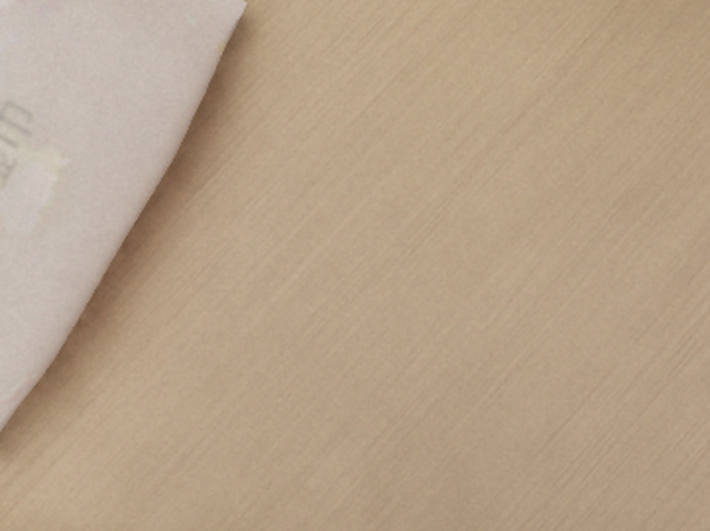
Which one is closer up, the surface at 439,459 or the surface at 144,77?
surface at 144,77
Tell me the distance from the viewpoint to the surface at 158,2. [cm]
33.9
I'd like the distance from the camera to the surface at 592,278. [cm]
39.5
Checking: how far is the surface at 421,177 from my camera right now (cm)?
38.2
